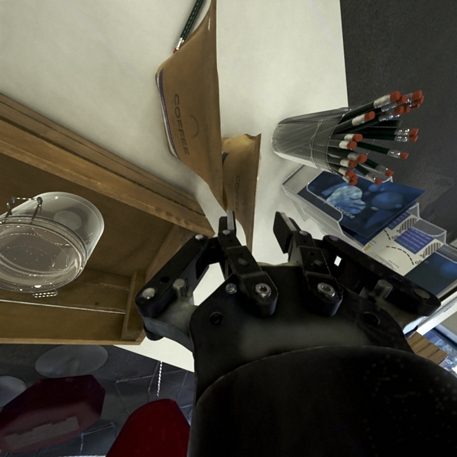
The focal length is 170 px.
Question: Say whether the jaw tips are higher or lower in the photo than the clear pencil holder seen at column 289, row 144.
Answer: Lower.

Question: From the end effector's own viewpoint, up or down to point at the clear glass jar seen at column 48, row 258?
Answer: Down.

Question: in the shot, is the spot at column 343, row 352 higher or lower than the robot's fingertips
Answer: Lower.

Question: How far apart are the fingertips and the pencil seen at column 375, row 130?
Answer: 0.199 m.

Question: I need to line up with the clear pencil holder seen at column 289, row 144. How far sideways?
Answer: Right: 0.075 m.

